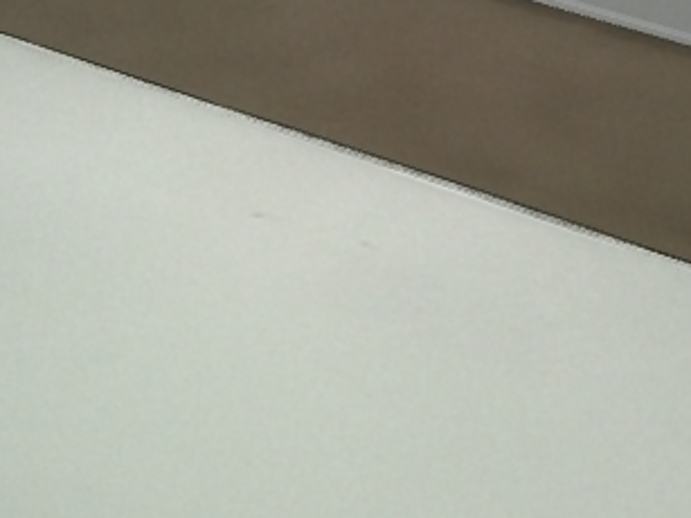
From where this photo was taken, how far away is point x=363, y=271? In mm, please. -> 1110 millimeters.
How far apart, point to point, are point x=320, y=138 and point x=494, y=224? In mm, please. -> 107 millimeters.
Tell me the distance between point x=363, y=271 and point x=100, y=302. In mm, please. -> 112 millimeters.
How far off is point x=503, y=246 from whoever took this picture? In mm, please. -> 1139 millimeters.
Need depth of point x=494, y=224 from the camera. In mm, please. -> 1159 millimeters.
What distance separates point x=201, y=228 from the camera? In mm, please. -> 1138 millimeters.
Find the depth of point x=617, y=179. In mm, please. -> 1202 millimeters.
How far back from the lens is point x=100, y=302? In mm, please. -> 1071 millimeters.
